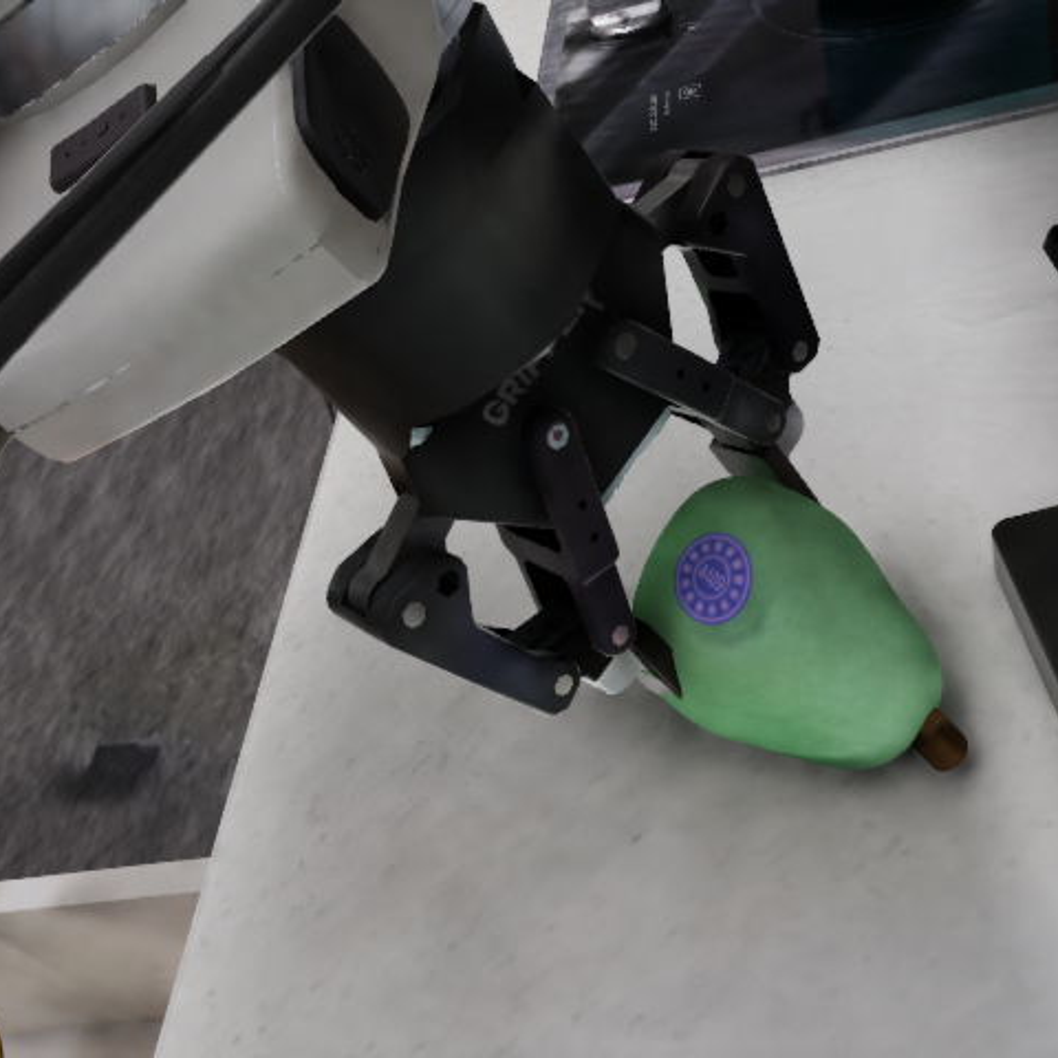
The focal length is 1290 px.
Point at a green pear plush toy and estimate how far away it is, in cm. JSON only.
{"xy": [719, 585], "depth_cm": 31.2}
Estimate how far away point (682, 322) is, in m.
0.486
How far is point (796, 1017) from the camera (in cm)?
29.0
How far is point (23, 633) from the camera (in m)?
1.910
